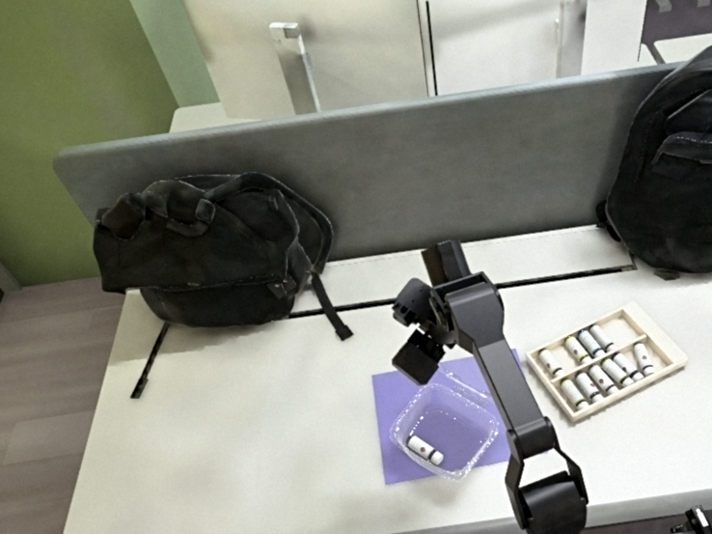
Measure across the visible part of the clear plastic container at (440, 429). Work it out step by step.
Actual size ≈ 17.8 cm
Edges: (418, 463), (472, 394)
Size in the image = √((472 − 418)² + (463 − 394)²) = 88 px
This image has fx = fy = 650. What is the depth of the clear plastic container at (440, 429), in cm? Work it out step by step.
Depth = focal length × actual size ÷ size in the image = 650 × 17.8 ÷ 88 = 131.5 cm
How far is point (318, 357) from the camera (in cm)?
147.2
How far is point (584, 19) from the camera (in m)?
1.64
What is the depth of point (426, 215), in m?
1.60
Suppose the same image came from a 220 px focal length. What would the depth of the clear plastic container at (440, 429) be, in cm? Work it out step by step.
Depth = focal length × actual size ÷ size in the image = 220 × 17.8 ÷ 88 = 44.5 cm
